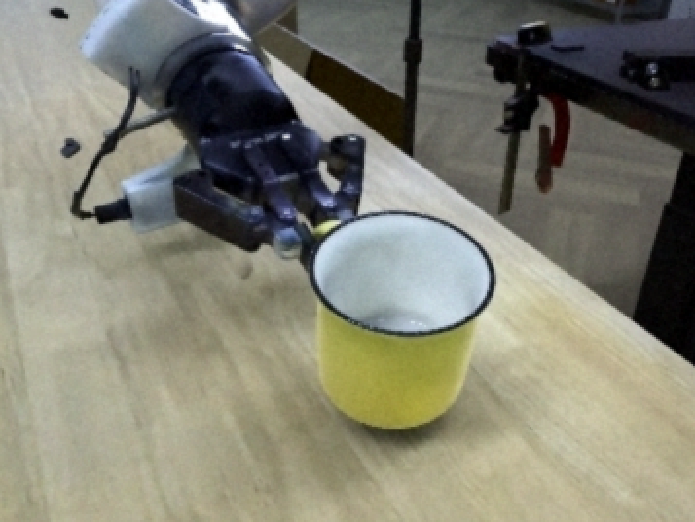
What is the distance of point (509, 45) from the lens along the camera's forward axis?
895 mm

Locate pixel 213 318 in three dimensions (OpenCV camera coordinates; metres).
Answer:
(-0.092, 0.041, 0.485)

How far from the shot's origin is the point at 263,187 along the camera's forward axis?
421mm

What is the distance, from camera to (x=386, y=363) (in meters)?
0.335

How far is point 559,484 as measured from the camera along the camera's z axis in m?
0.356

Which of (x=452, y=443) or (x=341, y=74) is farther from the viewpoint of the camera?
(x=341, y=74)

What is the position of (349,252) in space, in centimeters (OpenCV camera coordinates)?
(0.2, -0.4, 38.2)

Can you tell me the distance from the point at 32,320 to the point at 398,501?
0.285m

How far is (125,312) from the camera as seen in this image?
49.0 cm

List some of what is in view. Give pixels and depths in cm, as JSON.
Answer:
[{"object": "yellow mug", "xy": [366, 279], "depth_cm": 40.6}]

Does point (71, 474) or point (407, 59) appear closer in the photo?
point (71, 474)

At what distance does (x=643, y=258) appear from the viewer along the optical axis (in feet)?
6.403

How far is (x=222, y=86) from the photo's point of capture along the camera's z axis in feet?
1.478

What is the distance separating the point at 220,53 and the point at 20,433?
26.3cm

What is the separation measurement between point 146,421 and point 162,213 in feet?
0.608

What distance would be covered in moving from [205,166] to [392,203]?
0.805ft

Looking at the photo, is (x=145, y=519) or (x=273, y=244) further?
(x=273, y=244)

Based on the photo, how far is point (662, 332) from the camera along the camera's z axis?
0.834m
